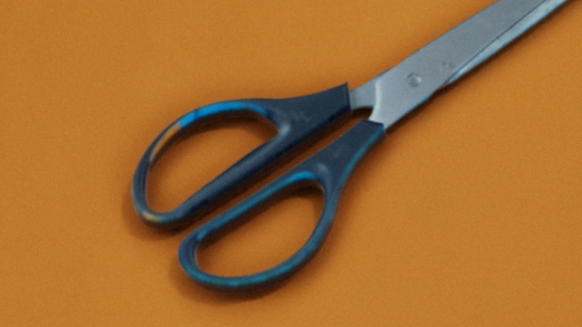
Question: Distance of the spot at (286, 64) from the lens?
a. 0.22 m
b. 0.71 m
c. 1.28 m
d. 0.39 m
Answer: c

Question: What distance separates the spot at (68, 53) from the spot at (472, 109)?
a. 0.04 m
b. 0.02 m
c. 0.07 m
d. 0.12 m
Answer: d

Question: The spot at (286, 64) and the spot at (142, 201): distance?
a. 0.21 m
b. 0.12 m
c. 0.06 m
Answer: c

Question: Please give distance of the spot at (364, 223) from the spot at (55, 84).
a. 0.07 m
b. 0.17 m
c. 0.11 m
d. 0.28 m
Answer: c

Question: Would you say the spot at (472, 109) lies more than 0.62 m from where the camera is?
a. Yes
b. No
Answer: a

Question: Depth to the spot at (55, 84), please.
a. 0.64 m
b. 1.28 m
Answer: b

